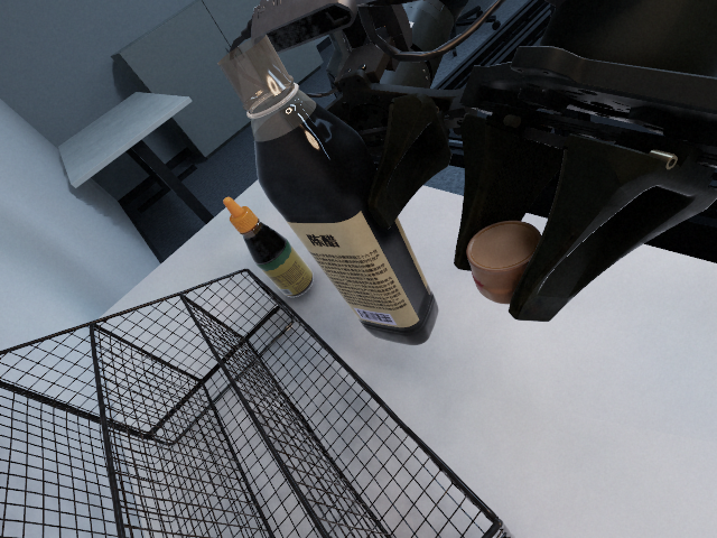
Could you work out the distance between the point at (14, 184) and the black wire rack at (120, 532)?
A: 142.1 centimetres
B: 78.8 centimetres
A
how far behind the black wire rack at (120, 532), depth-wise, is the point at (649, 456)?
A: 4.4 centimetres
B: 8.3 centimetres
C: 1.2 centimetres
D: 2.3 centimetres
B
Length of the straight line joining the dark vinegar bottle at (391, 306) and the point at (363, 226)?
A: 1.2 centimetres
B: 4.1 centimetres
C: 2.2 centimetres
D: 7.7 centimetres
D
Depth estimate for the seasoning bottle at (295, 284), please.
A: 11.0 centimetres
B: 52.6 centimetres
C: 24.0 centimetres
B
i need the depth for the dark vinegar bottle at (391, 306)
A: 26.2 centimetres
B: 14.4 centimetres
A
